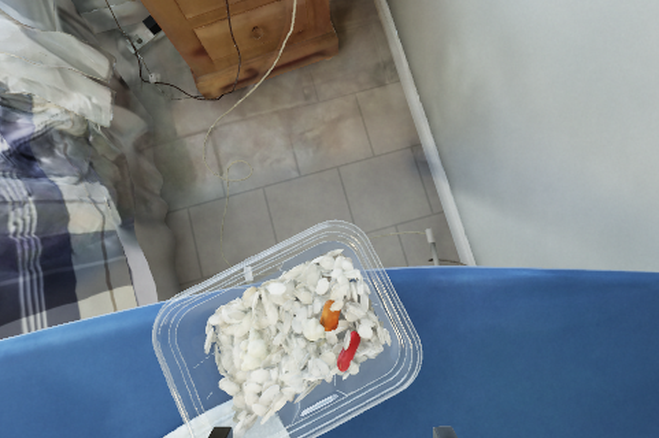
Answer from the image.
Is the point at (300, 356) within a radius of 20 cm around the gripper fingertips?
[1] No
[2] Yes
[2]

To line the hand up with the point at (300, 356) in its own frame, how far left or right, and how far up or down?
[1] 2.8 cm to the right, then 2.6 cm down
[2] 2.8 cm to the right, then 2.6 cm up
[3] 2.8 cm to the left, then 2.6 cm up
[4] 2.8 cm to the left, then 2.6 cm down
[4]

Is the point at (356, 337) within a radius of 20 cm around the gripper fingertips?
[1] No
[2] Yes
[2]

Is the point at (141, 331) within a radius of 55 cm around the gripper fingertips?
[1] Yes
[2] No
[1]

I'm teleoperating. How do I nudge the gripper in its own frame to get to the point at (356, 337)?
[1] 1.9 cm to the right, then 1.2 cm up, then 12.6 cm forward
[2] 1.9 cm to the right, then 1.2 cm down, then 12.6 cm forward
[2]

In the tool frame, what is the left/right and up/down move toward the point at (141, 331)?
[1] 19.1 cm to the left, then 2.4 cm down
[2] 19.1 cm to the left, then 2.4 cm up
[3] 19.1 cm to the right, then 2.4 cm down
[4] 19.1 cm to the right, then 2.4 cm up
[1]

